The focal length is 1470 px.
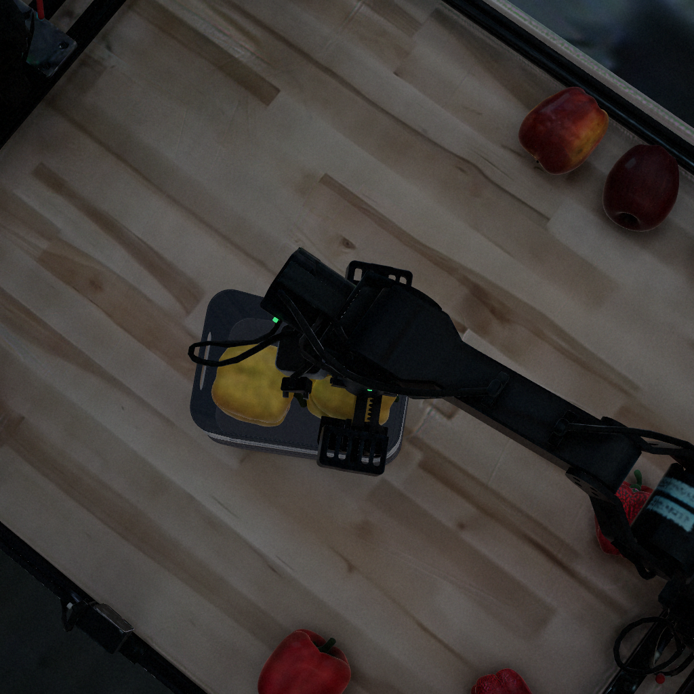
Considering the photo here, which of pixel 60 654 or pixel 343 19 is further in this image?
pixel 60 654

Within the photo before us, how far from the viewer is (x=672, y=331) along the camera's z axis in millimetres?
1499

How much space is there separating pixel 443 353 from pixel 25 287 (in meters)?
0.625

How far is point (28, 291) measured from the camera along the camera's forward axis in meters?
1.549

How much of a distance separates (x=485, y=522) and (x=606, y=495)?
1.458 ft

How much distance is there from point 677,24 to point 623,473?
5.223ft

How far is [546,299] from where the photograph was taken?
151.4 cm

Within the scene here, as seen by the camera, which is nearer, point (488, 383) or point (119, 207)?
point (488, 383)

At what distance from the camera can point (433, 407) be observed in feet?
4.912

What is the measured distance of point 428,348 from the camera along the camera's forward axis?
3.562 feet

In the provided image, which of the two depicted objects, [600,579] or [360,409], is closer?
[360,409]

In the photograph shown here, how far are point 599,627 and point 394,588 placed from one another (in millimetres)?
205

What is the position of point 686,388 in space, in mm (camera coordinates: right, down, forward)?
(344, 42, 1486)

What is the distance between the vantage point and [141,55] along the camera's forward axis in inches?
62.88

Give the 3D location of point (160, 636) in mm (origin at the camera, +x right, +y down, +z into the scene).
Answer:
(-186, 288, 1465)

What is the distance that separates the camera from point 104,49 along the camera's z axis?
1.601m

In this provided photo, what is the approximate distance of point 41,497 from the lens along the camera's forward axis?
1502mm
